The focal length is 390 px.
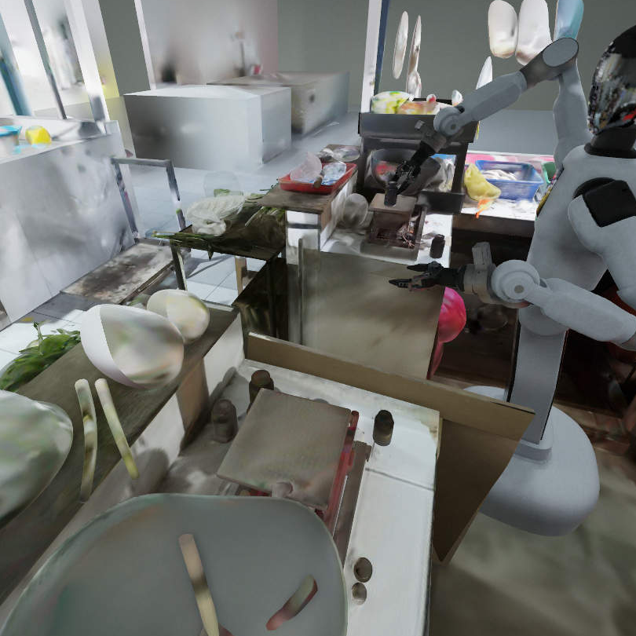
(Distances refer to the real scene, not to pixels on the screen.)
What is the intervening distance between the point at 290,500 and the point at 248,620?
0.157 meters

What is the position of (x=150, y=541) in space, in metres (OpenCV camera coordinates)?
(-0.206, 0.272, 0.479)

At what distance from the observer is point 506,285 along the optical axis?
880 mm

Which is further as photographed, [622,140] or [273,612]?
[622,140]

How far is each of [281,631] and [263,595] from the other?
0.132 ft

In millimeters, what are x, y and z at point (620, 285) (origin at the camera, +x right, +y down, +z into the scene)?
(673, -76, 928)

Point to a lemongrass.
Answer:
(87, 479)

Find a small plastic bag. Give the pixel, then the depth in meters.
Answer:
(206, 224), 1.829 meters

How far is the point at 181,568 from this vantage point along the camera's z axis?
0.489 metres

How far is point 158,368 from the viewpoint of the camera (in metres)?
0.696

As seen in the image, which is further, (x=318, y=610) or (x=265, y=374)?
(x=265, y=374)

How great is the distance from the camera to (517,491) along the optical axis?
4.911ft

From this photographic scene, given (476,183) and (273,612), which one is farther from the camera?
(476,183)

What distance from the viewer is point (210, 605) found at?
47.8cm

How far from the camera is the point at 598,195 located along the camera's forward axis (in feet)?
3.018

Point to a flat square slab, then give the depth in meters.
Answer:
(304, 461), 0.612 meters

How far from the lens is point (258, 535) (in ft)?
1.594

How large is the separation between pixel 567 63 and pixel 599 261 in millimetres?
635

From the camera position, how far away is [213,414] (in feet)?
2.636

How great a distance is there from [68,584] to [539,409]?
146.9cm
